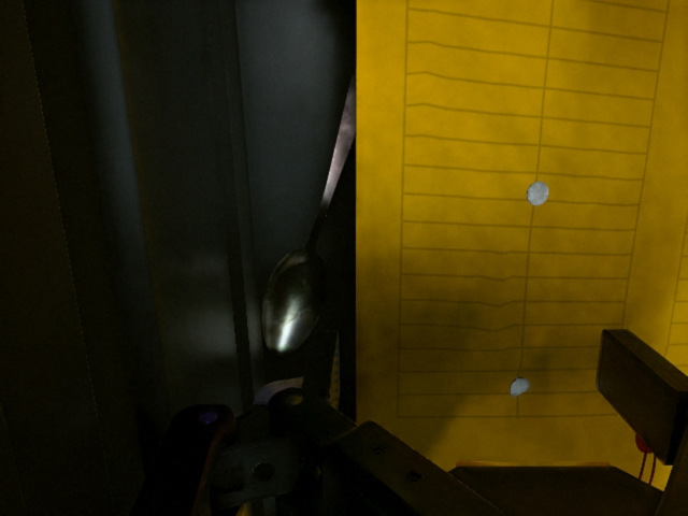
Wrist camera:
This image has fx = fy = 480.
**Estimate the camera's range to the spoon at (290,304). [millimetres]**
276 millimeters

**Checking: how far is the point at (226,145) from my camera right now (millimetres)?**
200 millimeters

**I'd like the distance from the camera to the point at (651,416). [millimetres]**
126 millimeters

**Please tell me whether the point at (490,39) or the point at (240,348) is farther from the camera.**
The point at (240,348)

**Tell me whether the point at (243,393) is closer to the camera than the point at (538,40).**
Nope

